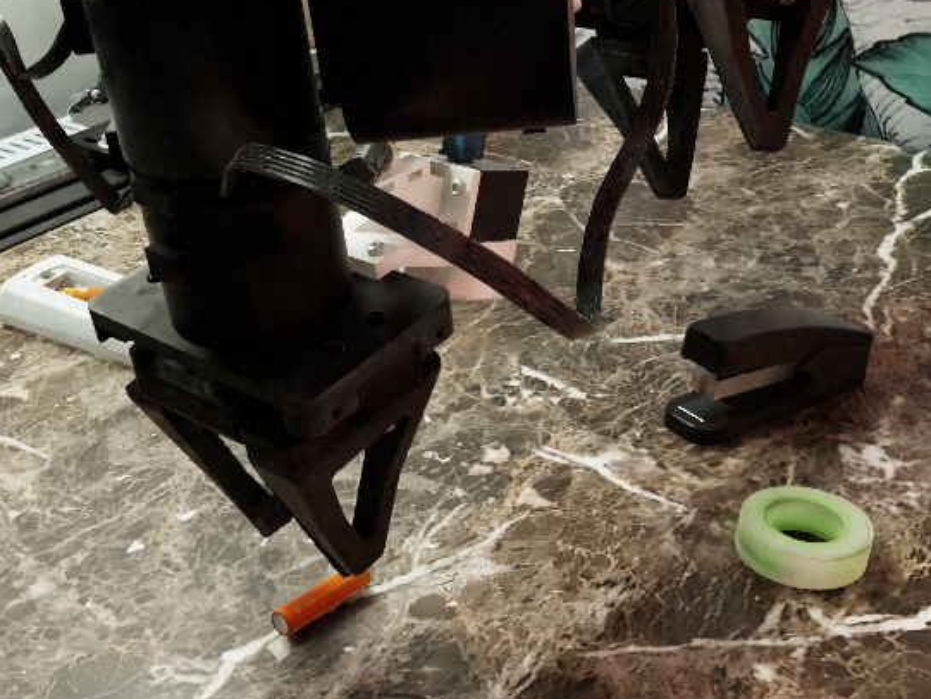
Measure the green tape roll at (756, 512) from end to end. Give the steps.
True size: about 4.7 cm
Edge pixels: (738, 524), (870, 551)
Size in the image = sqrt((870 - 738)^2 + (551 - 524)^2) = 135 px
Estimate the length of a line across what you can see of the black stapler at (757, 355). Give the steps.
True size: about 5.3 cm
Edge pixels: (739, 310), (783, 418)
Size in the image = sqrt((783 - 739)^2 + (418 - 310)^2) = 117 px
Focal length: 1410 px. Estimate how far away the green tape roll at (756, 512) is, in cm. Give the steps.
Depth = focal length * true size / size in the image = 1410 * 4.7 / 135 = 49.1 cm
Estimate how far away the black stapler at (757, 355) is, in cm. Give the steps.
Depth = focal length * true size / size in the image = 1410 * 5.3 / 117 = 63.9 cm
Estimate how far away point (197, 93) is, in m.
0.36
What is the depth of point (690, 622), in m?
0.51
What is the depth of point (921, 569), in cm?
53.3
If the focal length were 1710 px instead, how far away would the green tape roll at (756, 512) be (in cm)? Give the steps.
Depth = focal length * true size / size in the image = 1710 * 4.7 / 135 = 59.5 cm
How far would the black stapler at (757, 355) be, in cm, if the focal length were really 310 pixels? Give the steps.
Depth = focal length * true size / size in the image = 310 * 5.3 / 117 = 14.0 cm
